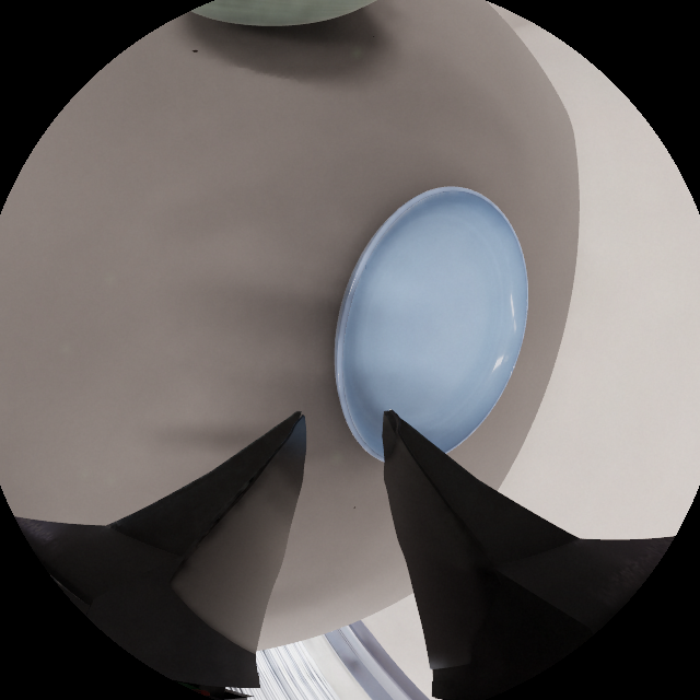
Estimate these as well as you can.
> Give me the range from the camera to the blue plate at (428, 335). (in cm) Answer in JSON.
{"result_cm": 17.3}
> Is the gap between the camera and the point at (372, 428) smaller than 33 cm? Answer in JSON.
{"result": true}
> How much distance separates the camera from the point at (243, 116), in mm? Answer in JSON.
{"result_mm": 81}
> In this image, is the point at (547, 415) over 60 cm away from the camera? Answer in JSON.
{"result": false}
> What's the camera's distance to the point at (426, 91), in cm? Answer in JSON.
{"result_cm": 11.6}
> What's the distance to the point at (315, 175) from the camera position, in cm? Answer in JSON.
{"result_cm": 11.0}
